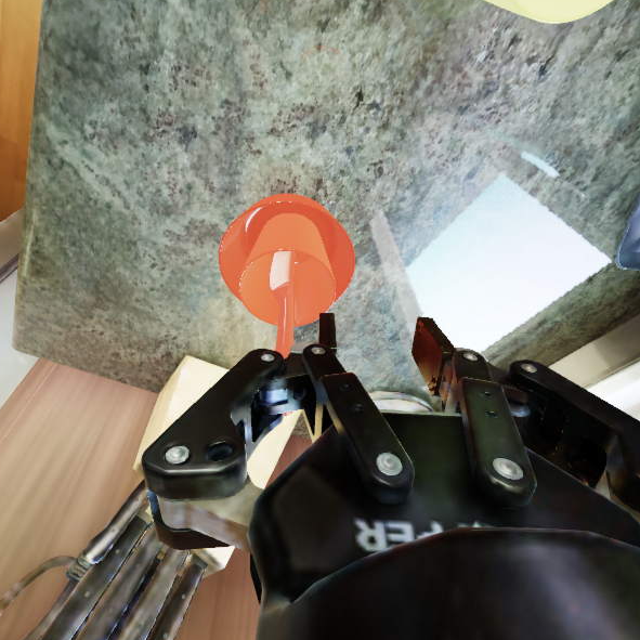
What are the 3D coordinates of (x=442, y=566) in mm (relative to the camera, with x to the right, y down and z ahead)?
(14, 28, 39)

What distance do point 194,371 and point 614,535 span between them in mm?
419

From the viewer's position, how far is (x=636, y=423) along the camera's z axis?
0.318ft

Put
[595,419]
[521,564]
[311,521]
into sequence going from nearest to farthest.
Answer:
[521,564], [311,521], [595,419]

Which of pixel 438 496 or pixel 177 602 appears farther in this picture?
pixel 177 602

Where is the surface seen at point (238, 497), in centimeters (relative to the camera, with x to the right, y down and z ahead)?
(-1.9, 4.2, 7.9)

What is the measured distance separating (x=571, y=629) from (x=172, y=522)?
7.7 centimetres

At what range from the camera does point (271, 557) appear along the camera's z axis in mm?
63

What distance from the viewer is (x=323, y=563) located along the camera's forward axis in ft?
0.200

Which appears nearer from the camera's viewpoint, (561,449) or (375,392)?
(561,449)

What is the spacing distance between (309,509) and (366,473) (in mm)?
14

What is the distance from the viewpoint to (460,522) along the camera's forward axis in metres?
0.070

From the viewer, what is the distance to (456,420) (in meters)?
0.098

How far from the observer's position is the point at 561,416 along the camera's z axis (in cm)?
11.5

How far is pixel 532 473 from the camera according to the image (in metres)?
0.074

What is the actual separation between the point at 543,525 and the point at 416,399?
45.3cm

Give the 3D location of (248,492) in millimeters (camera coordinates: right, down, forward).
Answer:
(-17, 41, 81)

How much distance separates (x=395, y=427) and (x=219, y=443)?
47 millimetres

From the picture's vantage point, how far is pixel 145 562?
0.287m

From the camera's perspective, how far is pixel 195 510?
3.04 inches

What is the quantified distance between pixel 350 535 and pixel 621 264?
0.445m

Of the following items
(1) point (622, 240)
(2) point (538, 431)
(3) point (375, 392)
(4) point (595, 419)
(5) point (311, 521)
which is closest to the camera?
(5) point (311, 521)

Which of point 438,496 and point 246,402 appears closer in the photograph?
point 438,496
